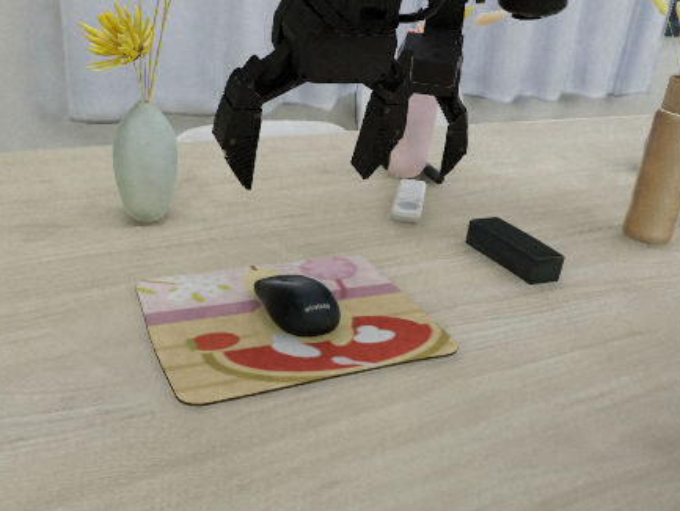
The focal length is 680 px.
What is the range offset of the white rectangular bar located at x=410, y=189 behind the pale green vase located at x=138, y=151? Tell me briefly.

Around 20.8 centimeters deeper.

How much larger is the depth of the light brown cylindrical container located at x=649, y=224 than that of point x=357, y=455? Tell me briefly.

39.8 centimeters behind.

From the camera, how far is the black rectangular block located at x=534, y=257? Tell me briefly.

Maybe 74.5 centimeters.

Need depth of point x=617, y=161 from the camera. Tell me briefly.

125.2 centimeters.

What's the depth of point x=234, y=191 in this frame? Tell me briefly.

Point x=234, y=191 sits about 93.2 centimeters away.

Need depth of point x=606, y=129 from the camera. Tell me briefly.

I'd say 147.2 centimeters.

Tell me the distance from the camera to point x=424, y=46. Tell me briefly.

About 72.3 centimeters from the camera.

Depth of point x=332, y=305 from the viewer? Tell me briefly.

Maybe 61.7 centimeters.

